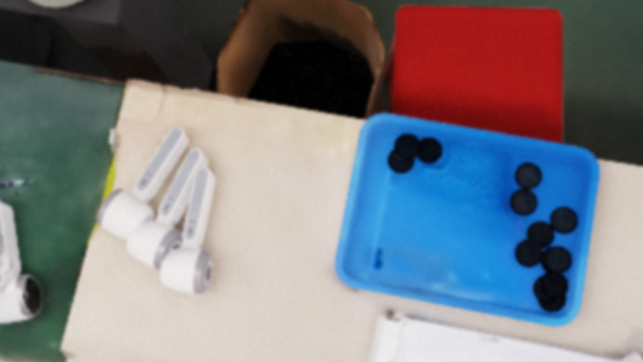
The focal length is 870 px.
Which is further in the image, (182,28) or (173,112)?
(182,28)

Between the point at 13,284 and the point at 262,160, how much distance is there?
0.373m

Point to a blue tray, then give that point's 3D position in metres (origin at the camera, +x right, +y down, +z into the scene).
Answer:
[463, 201], at (0.196, 0.029, 1.194)

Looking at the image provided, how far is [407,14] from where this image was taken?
5.122ft

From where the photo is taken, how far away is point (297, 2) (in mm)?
1624

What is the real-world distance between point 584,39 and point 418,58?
64.8 cm

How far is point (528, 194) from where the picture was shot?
1.186m

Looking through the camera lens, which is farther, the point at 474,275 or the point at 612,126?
the point at 612,126

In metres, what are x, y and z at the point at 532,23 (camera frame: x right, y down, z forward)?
(0.374, -0.280, 1.540)

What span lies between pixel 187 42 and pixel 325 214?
763 mm

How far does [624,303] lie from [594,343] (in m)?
0.067

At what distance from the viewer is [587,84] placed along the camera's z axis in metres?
1.989

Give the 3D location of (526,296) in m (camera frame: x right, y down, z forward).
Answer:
(0.275, 0.155, 1.164)

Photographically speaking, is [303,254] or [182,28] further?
[182,28]

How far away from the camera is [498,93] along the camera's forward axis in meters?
1.521

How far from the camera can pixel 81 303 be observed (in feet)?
3.985

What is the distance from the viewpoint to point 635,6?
2.013m

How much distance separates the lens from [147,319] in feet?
3.947
